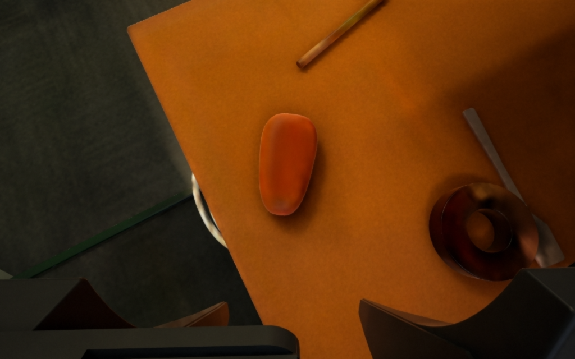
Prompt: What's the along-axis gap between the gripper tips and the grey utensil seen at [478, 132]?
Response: About 5.2 inches.

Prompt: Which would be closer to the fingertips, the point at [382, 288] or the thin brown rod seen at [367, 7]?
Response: The point at [382, 288].

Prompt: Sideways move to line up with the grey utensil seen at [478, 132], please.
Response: Right: 6.8 inches.

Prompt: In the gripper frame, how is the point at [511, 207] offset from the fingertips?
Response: Right: 6.9 inches; up: 0.7 inches; forward: 3.0 inches.

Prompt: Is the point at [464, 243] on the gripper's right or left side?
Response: Right.

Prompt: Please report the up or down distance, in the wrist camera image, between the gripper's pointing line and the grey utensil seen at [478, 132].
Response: Up: 2.4 inches.

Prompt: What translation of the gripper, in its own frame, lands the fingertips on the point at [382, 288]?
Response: Right: 2.9 inches; down: 1.8 inches; forward: 2.1 inches.

